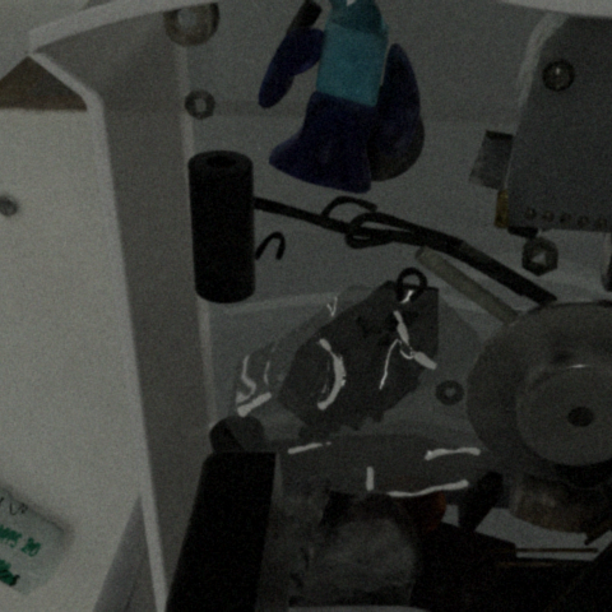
1. How much more must the gripper move forward for its fingers to be level with the black looped cord @ (422, 239)? Answer in centimetres.
It's 9 centimeters.
2. How far to go forward till I'm level with the gray flat component? Answer in centimetres.
The gray flat component: 8 centimeters.
3. Determine the left-right offset of the gray flat component from the fingertips. Answer in centimetres.
That's 3 centimeters right.
4. Estimate how much forward motion is left before the fingertips draw even with the black spacer @ (232, 196). Answer in centimetres.
It's 9 centimeters.
5. For pixel (116, 517), what's the left/right correction for the gripper? Answer in centimetres.
Roughly 11 centimeters left.
6. What lateral correction lines the TCP up with the black spacer @ (232, 196)? Answer in centimetres.
About 4 centimeters left.
7. By how much, and which way, is pixel (504, 588) off to the side of the gripper? Answer in centimetres.
Roughly 2 centimeters right.
8. How far must you still advance to be level with the metal pulley? Answer in centimetres.
I'd say 8 centimeters.
